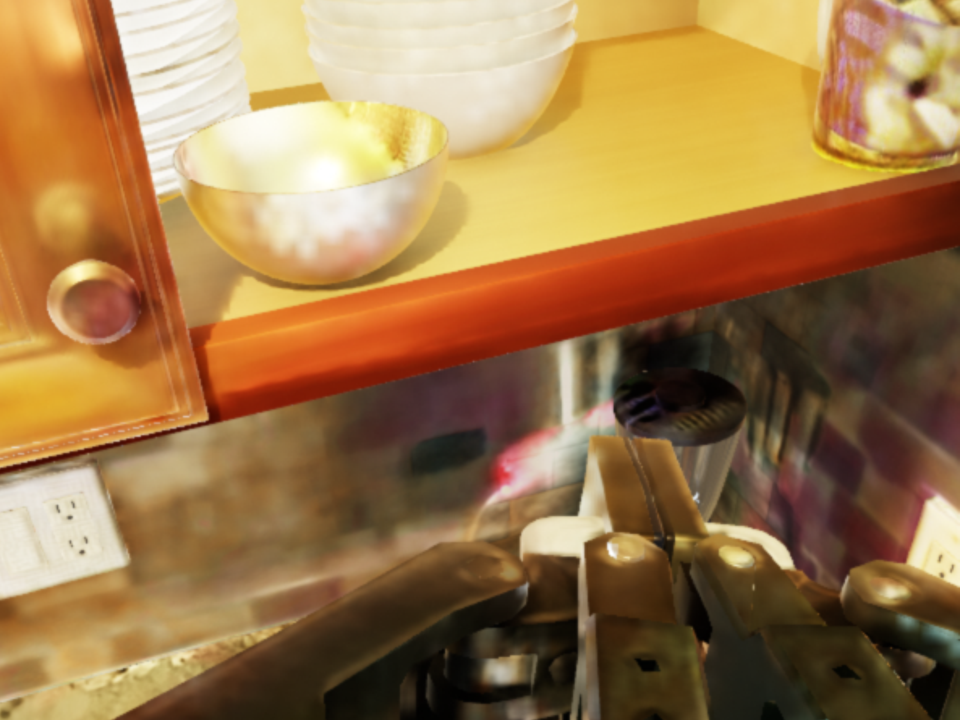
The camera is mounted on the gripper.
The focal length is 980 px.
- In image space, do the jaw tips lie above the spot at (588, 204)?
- No
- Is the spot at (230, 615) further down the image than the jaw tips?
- Yes
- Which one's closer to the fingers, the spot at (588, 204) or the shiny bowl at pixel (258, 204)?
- The shiny bowl at pixel (258, 204)
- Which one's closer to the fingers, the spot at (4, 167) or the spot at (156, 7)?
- The spot at (4, 167)
